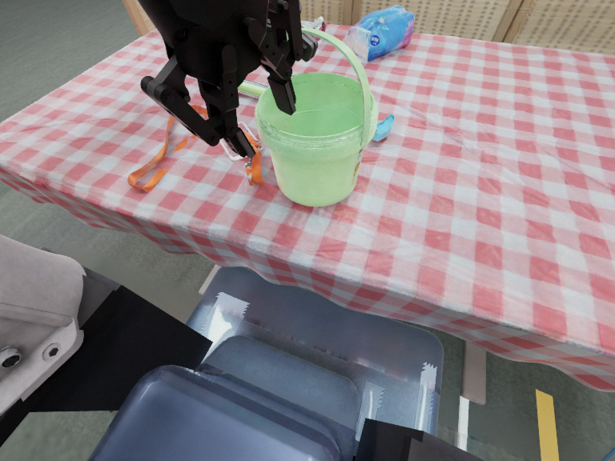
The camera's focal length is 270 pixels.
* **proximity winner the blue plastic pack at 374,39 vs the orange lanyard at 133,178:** the orange lanyard
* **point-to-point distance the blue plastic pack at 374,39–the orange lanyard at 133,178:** 0.560 m
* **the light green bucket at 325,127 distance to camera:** 0.410 m
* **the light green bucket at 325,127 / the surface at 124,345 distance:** 0.422 m
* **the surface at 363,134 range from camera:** 0.282 m
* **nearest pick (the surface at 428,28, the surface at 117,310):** the surface at 117,310
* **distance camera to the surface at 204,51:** 0.174 m
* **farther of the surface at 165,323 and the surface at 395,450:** the surface at 165,323
